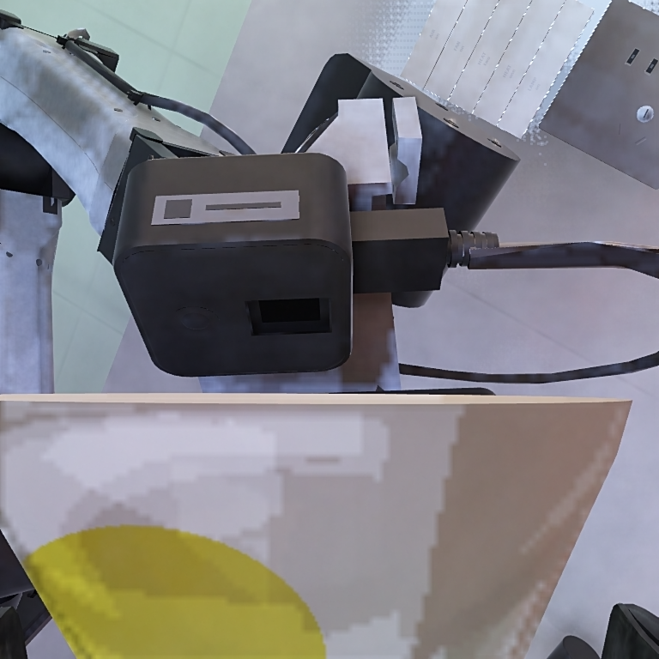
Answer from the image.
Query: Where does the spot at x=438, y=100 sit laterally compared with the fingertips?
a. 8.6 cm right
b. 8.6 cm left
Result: a
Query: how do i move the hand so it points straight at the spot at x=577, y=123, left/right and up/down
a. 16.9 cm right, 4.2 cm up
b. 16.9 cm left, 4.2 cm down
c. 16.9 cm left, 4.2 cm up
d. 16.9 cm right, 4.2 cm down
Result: a
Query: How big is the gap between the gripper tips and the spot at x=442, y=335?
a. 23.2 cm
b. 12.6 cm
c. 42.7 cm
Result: c
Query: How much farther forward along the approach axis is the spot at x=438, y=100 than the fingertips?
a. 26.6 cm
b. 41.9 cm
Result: b
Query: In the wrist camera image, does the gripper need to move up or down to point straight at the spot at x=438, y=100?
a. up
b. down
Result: a
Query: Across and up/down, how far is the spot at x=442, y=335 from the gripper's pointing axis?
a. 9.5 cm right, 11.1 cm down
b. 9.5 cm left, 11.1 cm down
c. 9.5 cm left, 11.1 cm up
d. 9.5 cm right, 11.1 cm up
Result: a
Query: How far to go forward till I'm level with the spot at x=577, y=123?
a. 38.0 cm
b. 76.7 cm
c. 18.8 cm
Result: a
